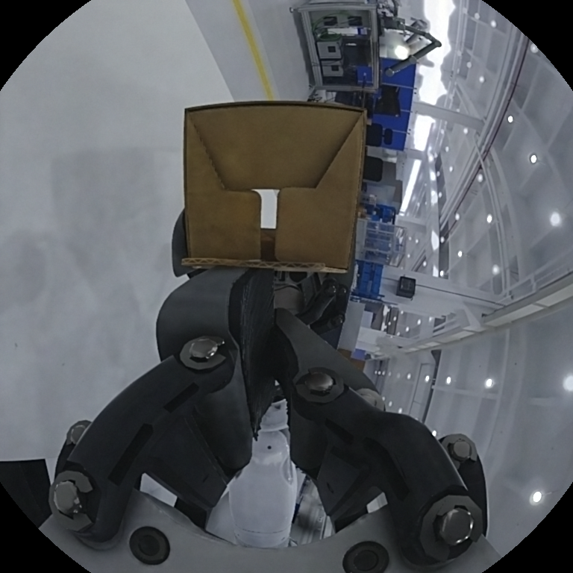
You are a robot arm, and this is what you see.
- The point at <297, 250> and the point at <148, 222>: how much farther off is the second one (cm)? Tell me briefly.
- Roughly 14.3 cm.
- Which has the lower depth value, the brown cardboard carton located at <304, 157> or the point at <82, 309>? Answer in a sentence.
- The brown cardboard carton located at <304, 157> is nearer.
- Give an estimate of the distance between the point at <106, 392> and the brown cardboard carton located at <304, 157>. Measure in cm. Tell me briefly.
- About 32.5 cm.
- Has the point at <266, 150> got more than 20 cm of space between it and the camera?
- no
